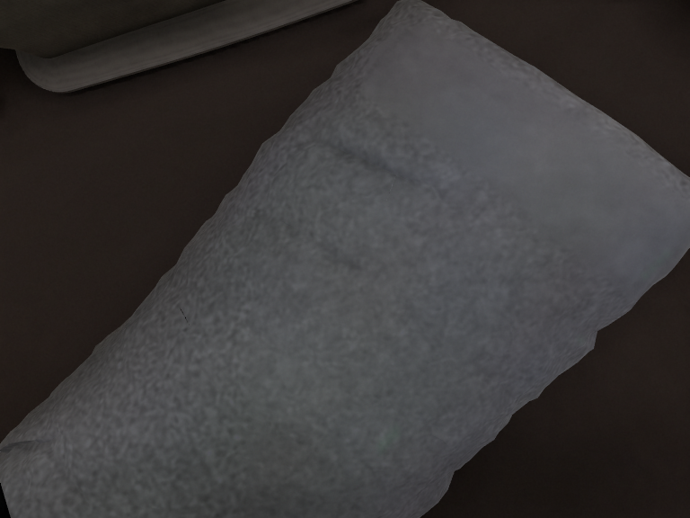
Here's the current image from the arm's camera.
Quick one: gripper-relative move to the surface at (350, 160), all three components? Left 0.1 cm, up 2.0 cm, forward 5.9 cm.
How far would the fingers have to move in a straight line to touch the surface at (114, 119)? Around 16.8 cm.
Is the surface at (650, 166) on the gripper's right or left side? Right.
